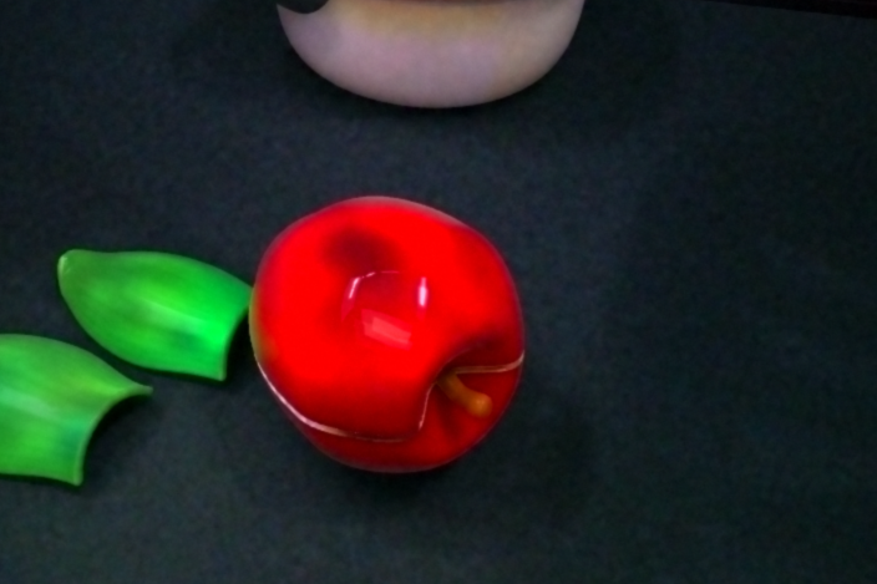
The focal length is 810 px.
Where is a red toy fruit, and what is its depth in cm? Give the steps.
Location: (416, 301)
Endpoints: (270, 382), (484, 237)
Apparent size = sqrt((484 - 270)^2 + (382 - 237)^2) = 258 px
Physical size ≈ 4.9 cm
Distance from the camera = focal length * physical size / apparent size = 810 * 4.9 / 258 = 15.4 cm
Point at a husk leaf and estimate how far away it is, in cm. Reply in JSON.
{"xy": [5, 396], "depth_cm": 17.3}
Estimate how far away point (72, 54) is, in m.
0.287
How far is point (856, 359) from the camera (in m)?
0.202
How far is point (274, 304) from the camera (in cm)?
15.1
